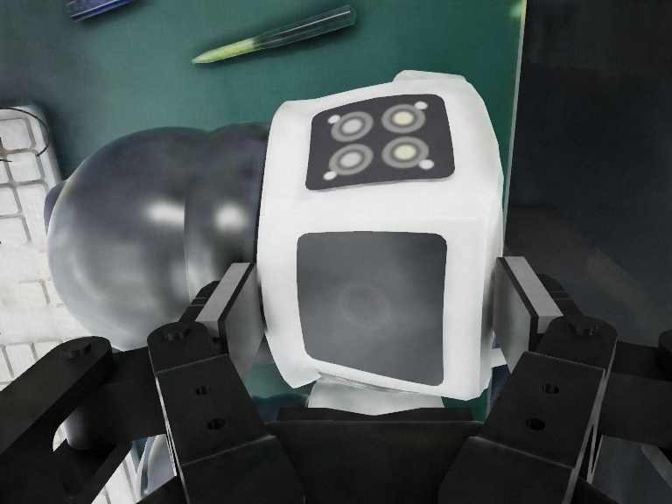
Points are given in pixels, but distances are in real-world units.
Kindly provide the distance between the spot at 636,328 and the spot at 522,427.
639 millimetres.
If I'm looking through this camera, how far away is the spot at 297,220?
145 millimetres.
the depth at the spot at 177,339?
110 millimetres.
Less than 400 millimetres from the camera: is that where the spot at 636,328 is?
No.
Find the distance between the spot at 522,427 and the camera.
73 millimetres.
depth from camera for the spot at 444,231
132 millimetres.
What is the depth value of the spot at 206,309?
125 millimetres.
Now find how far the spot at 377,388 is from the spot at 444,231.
64 millimetres.
